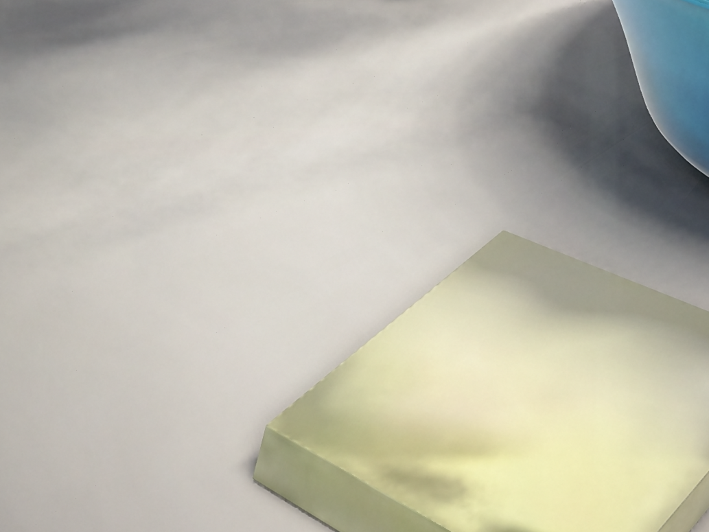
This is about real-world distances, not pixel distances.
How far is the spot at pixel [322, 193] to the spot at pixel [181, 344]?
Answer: 70 mm
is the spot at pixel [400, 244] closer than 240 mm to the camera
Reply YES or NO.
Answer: NO
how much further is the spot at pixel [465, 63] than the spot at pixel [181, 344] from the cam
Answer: 102 mm
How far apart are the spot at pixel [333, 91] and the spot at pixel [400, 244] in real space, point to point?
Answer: 86 mm
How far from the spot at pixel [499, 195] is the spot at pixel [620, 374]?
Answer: 90 mm
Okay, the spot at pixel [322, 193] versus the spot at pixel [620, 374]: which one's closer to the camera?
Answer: The spot at pixel [620, 374]
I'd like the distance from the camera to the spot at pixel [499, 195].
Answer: 363 mm
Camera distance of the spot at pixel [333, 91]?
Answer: 418 mm
